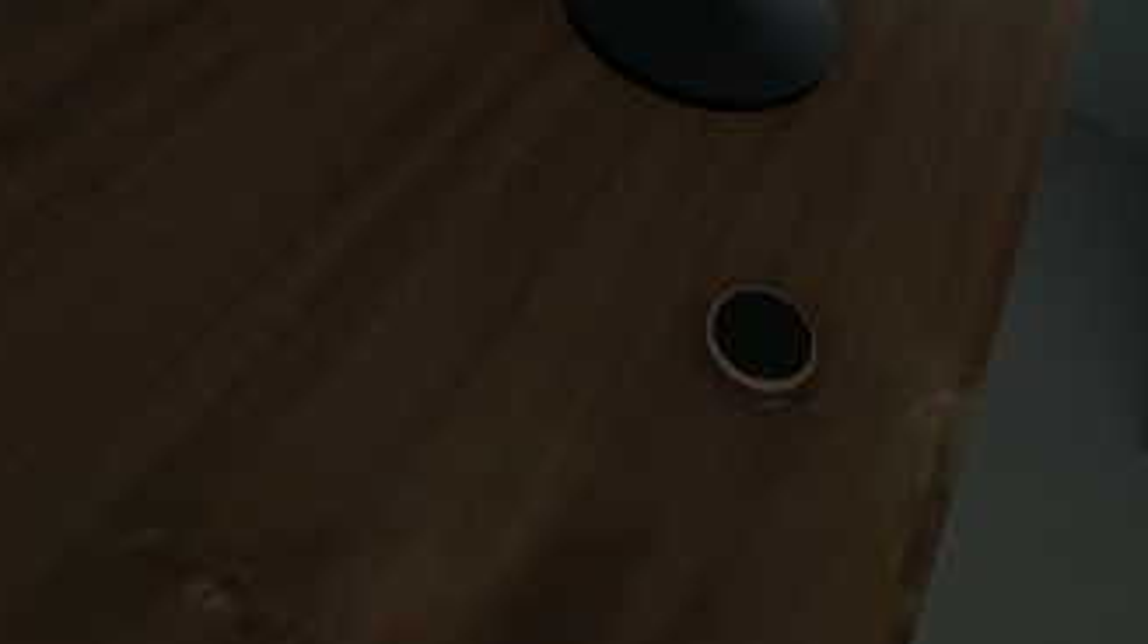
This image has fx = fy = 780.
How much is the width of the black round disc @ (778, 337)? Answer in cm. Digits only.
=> 4.5
